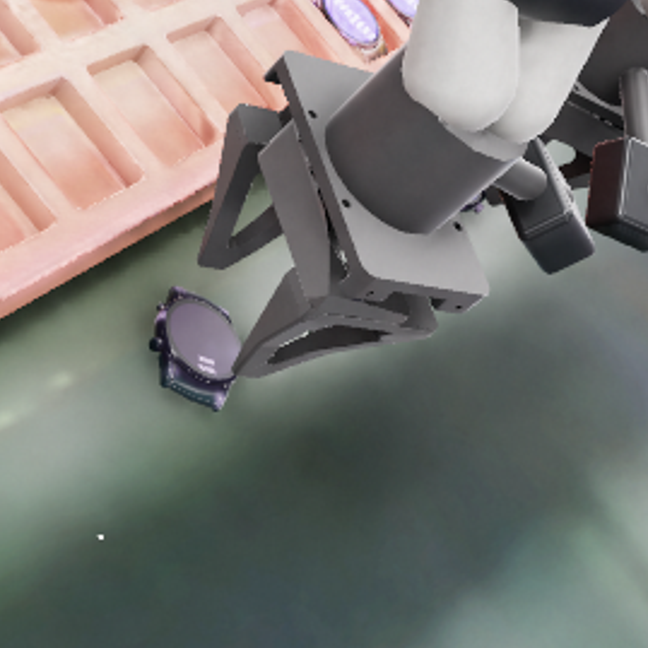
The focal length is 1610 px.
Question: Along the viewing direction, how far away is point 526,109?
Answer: 55.5cm

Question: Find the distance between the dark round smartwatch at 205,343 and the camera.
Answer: 66.2cm

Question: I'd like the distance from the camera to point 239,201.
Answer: 63.1cm

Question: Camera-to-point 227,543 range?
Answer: 62.4cm

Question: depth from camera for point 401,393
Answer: 74.6cm

